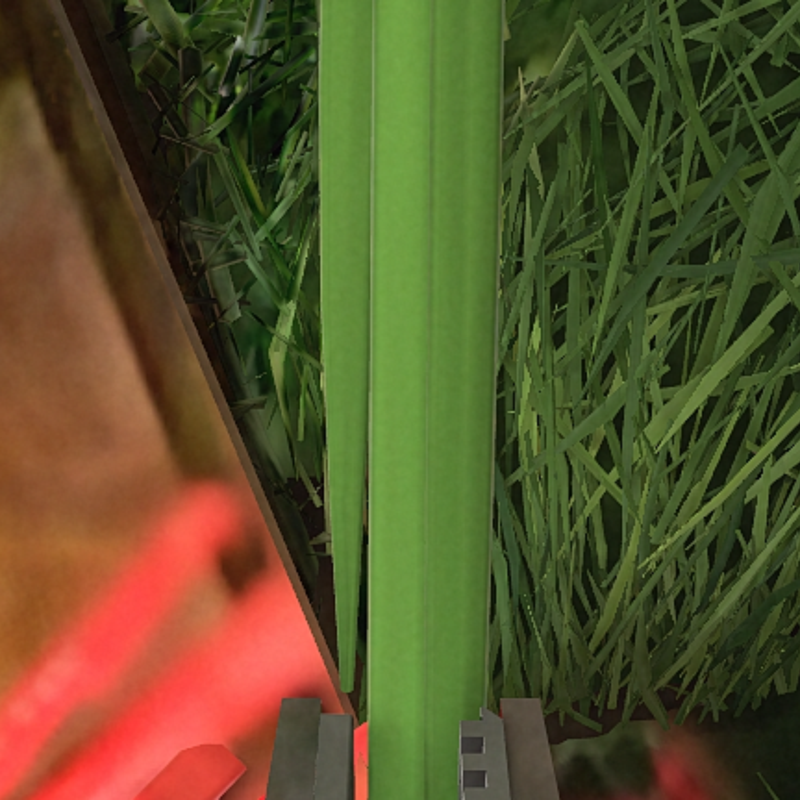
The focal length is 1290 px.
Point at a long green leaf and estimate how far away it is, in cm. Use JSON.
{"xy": [415, 300], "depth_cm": 11.2}
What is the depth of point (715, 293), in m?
0.45
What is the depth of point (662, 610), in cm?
50.9
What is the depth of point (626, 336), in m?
0.46
